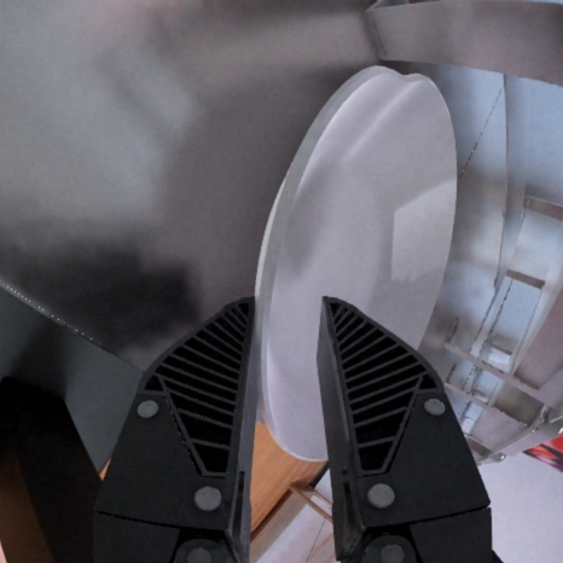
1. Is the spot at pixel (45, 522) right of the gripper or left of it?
That's left.
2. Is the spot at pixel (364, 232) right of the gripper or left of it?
That's right.
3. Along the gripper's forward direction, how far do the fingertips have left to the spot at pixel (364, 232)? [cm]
6.6 cm from the fingertips.
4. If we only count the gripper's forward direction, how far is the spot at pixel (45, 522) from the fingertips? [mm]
About 6 mm along the axis.
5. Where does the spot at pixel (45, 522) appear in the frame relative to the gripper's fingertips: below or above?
In the frame, the spot at pixel (45, 522) is below the gripper's fingertips.
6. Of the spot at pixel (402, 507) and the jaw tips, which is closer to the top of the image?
The jaw tips are closer to the top edge than the spot at pixel (402, 507).
